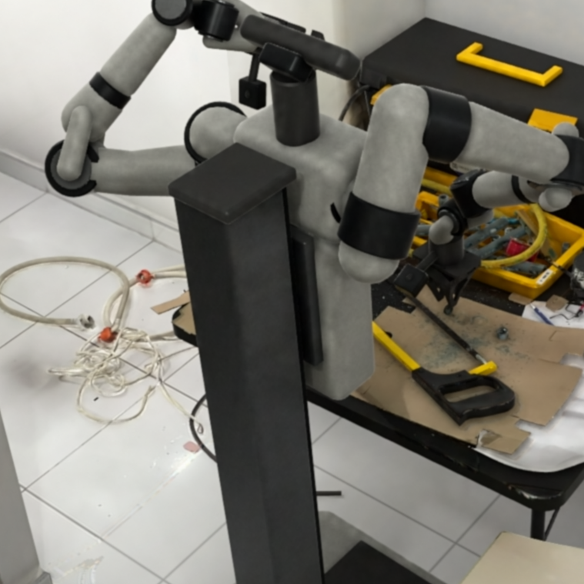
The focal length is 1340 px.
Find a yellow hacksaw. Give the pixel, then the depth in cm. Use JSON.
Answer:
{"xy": [482, 405], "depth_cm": 206.1}

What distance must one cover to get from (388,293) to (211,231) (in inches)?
28.15

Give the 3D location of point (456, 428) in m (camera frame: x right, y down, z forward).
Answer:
(0.254, 0.210, 2.059)

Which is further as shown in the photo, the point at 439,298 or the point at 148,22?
the point at 439,298

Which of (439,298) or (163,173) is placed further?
(439,298)

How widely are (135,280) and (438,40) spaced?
1301 millimetres

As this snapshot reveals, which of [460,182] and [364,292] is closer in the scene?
[364,292]

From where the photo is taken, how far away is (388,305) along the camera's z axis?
231.2cm

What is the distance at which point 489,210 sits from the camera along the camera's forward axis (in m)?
2.05

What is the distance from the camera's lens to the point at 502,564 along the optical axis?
1555 millimetres

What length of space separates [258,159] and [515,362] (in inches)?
26.22

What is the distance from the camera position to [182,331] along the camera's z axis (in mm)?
2309

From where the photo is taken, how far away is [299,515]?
2040 millimetres

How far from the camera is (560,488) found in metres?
1.95

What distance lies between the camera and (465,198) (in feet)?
6.71

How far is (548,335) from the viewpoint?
2.20m

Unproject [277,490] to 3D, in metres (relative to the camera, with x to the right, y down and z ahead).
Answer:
(-0.021, 0.290, 1.965)

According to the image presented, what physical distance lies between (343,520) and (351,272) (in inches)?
39.95
